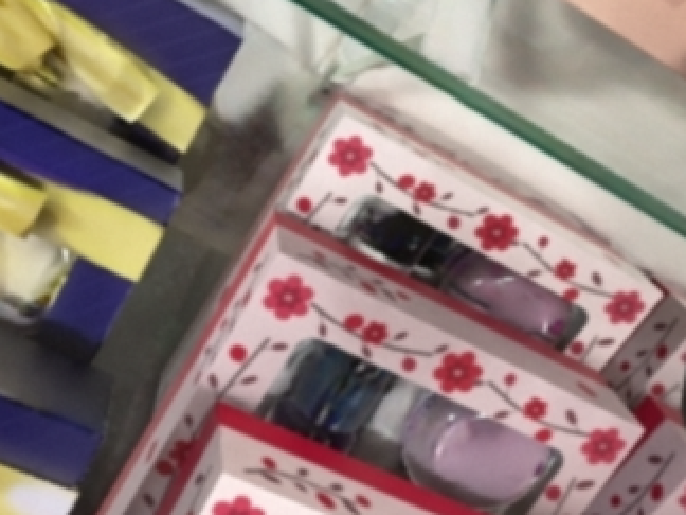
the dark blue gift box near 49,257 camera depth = 25.1 centimeters
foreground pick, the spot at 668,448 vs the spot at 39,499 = the spot at 39,499
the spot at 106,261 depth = 25.5 centimeters
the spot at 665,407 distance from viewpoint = 34.8 centimeters
